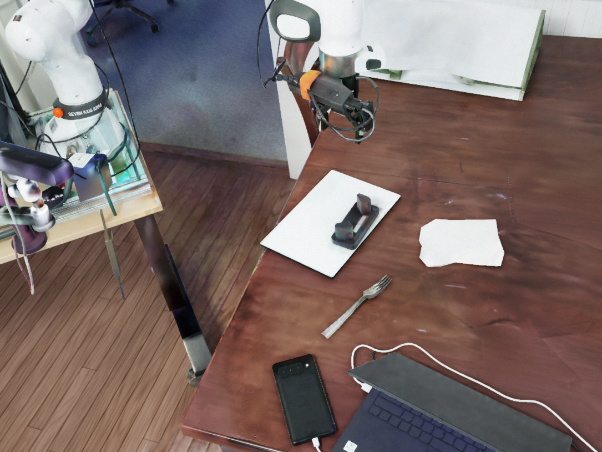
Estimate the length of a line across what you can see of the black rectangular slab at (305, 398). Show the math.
True size ≈ 8.1 cm
Edges: (281, 405), (325, 393)
Size in the image = √((325 − 281)² + (405 − 393)²) = 46 px
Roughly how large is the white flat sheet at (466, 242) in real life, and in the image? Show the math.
True size ≈ 17.3 cm
Edges: (420, 243), (500, 242)
Size in the image = √((500 − 420)² + (243 − 242)²) = 80 px
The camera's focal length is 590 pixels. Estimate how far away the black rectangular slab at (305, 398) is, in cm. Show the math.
Depth = focal length × true size / size in the image = 590 × 8.1 / 46 = 103.9 cm
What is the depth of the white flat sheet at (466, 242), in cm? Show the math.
Depth = focal length × true size / size in the image = 590 × 17.3 / 80 = 127.6 cm
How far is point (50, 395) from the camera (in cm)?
202.4
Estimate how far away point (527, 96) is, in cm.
166.0
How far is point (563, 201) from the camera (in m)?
1.368
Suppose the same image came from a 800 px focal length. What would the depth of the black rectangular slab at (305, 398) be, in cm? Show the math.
Depth = focal length × true size / size in the image = 800 × 8.1 / 46 = 140.9 cm
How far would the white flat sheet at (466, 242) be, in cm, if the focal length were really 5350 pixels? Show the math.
Depth = focal length × true size / size in the image = 5350 × 17.3 / 80 = 1156.9 cm
